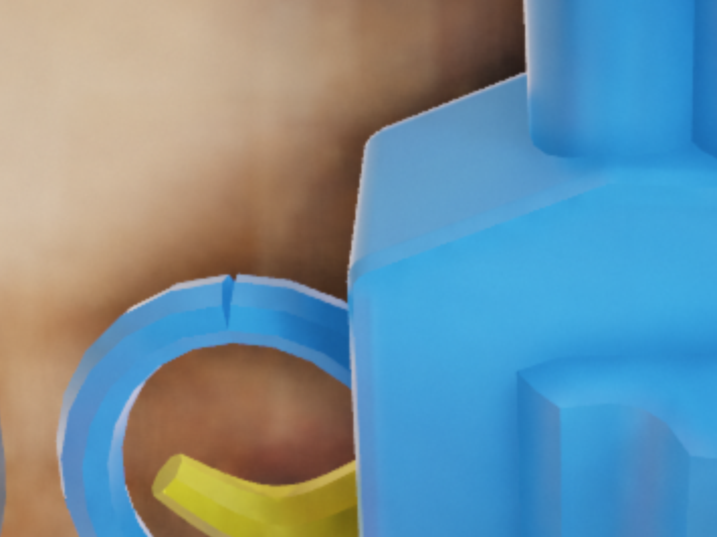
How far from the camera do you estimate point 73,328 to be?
0.416 ft

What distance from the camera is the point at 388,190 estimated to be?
0.098m

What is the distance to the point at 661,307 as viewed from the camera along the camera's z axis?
93mm

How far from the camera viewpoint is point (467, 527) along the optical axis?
10.5cm

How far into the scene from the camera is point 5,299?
0.126 metres

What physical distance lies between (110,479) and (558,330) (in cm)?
3.4

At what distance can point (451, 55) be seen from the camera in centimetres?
11.0

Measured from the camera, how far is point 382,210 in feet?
0.317

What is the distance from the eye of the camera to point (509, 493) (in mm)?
103

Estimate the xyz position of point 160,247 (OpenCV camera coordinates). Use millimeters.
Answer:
(-14, -2, 122)

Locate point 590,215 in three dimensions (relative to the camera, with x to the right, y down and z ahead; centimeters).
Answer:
(1.2, -0.3, 8.9)

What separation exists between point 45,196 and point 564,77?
45 millimetres

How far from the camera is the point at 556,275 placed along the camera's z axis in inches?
3.62

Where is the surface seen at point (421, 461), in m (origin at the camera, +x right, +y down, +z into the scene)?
(0.004, 0.011, 0.101)
